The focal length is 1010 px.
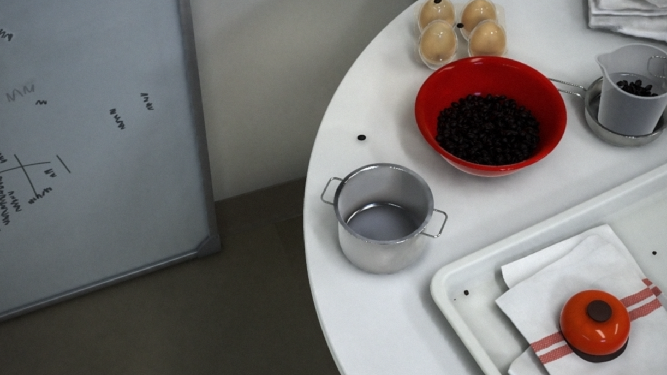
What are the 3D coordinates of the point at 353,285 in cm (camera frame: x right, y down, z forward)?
(2.1, 10.1, 103.0)

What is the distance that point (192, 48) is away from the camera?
5.022 feet

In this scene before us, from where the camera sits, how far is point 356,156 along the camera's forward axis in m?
1.13

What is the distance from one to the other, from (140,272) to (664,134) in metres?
1.08

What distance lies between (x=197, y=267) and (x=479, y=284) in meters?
0.99

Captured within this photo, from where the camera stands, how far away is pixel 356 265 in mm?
1045

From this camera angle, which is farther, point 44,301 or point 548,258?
point 44,301

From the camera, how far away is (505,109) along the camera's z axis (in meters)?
1.14

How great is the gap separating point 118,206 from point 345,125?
0.71m

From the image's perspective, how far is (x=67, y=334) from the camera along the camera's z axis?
1835mm

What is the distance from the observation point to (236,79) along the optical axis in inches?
65.25

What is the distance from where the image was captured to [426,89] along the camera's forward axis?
3.666 ft

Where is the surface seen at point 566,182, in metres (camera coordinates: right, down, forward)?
(0.255, -0.005, 1.102)

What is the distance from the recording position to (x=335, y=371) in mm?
1781

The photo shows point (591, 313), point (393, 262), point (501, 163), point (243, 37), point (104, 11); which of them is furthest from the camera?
point (243, 37)

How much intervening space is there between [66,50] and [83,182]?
11.41 inches

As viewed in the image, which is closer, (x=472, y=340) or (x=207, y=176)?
(x=472, y=340)

